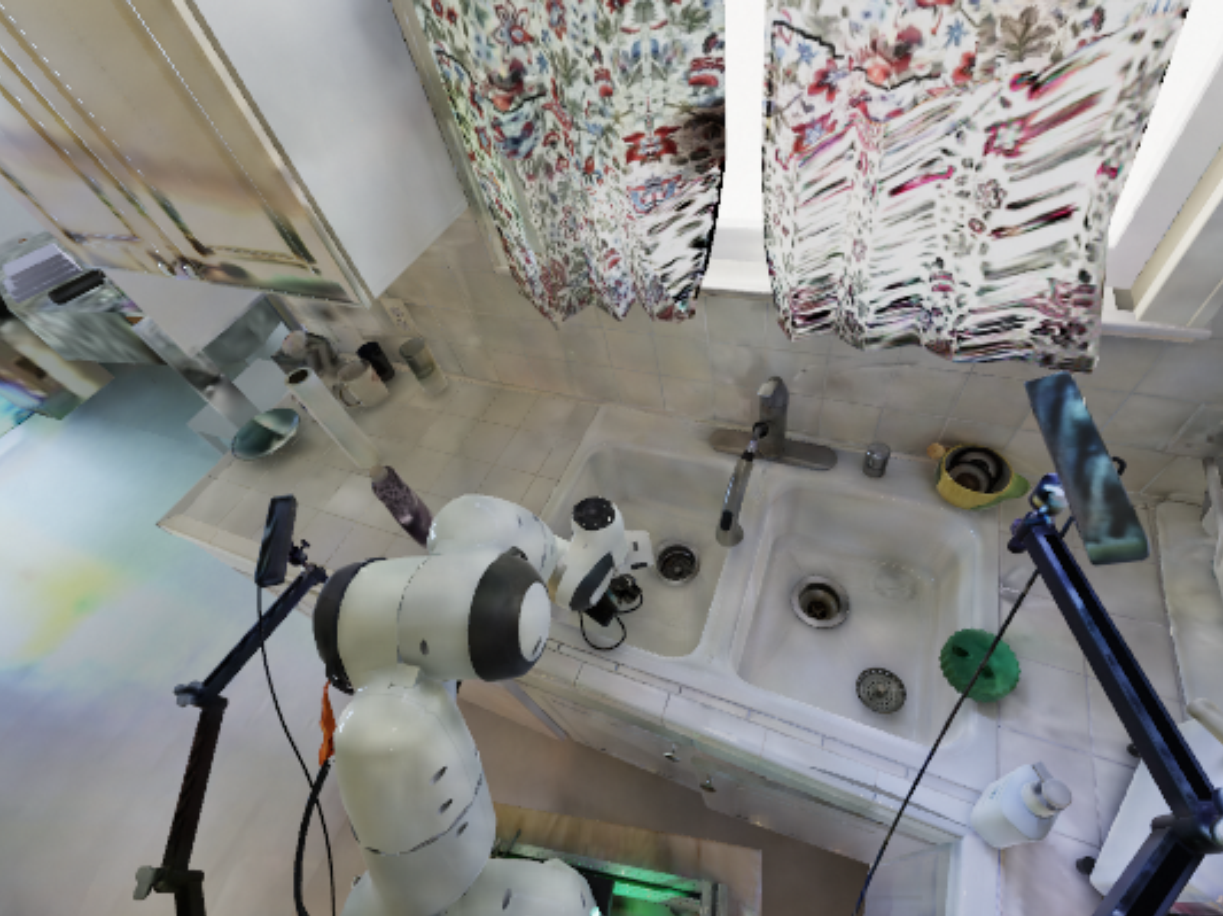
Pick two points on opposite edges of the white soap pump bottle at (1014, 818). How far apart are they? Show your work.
Actual size: about 7.7 cm
Edges: (995, 783), (1028, 842)
Size in the image = sqrt((1028 - 995)^2 + (842 - 783)^2) = 68 px
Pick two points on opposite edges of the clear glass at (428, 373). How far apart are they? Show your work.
Actual size: about 14.3 cm
Edges: (408, 342), (440, 391)
Size in the image = sqrt((440 - 408)^2 + (391 - 342)^2) = 59 px
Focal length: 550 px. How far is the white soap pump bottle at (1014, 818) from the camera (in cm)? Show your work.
Distance from the camera = focal length * actual size / size in the image = 550 * 7.7 / 68 = 62.3 cm
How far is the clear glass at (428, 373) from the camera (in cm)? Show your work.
Distance from the camera = focal length * actual size / size in the image = 550 * 14.3 / 59 = 133.3 cm
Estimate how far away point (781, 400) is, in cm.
100.6
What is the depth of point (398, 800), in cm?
41.7
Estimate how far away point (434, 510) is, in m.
1.200
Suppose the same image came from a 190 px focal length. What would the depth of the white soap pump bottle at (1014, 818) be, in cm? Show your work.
Distance from the camera = focal length * actual size / size in the image = 190 * 7.7 / 68 = 21.5 cm
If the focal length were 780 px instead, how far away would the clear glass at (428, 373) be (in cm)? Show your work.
Distance from the camera = focal length * actual size / size in the image = 780 * 14.3 / 59 = 189.1 cm
